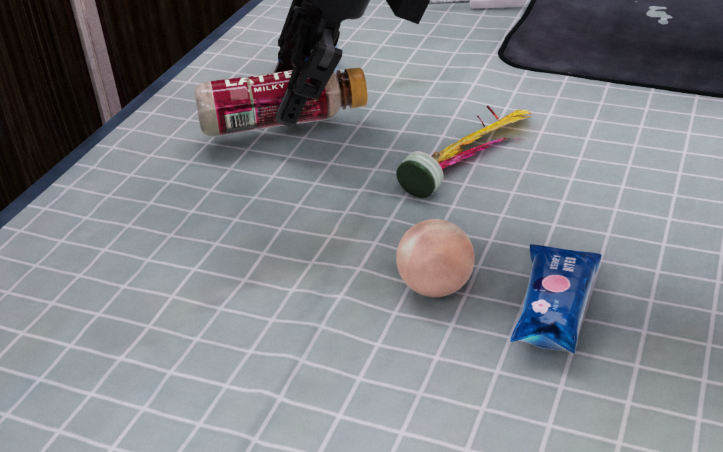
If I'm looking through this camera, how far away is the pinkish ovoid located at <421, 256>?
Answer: 72 centimeters
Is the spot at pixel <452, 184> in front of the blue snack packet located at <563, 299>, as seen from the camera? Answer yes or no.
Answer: no
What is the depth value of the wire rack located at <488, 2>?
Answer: 121 centimeters
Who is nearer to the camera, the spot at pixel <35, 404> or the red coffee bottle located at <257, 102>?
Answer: the spot at pixel <35, 404>
